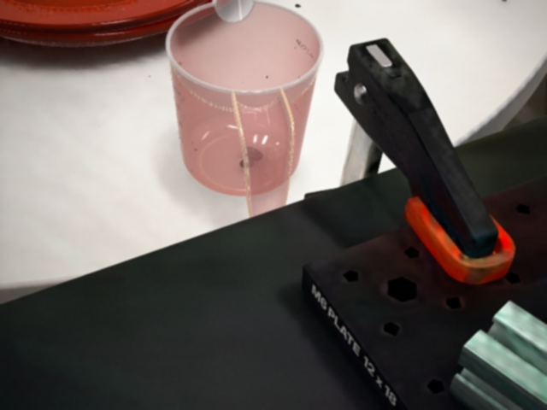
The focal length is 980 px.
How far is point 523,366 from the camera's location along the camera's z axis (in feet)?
0.932

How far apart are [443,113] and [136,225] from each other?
21.0 cm

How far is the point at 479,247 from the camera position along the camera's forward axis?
0.336 m

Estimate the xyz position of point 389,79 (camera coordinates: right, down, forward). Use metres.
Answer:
(0.043, -0.047, 0.364)

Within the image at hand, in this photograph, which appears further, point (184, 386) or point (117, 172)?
point (117, 172)

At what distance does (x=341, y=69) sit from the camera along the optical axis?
63.9cm

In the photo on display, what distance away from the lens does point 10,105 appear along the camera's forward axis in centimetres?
59.7

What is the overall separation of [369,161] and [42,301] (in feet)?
0.461

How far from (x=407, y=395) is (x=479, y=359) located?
3.0cm

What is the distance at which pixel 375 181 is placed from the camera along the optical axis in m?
0.390

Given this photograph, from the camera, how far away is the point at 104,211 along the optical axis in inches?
21.16

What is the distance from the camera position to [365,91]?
1.221 feet

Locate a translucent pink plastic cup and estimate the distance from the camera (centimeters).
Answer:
(264, 108), 48.9 centimeters

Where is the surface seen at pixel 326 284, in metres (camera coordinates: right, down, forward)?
(0.018, 0.027, 0.335)

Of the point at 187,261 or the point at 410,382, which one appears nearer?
the point at 410,382

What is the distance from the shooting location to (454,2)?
70.2 cm

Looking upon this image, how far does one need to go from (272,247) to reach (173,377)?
0.067 metres

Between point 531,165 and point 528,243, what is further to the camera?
point 531,165
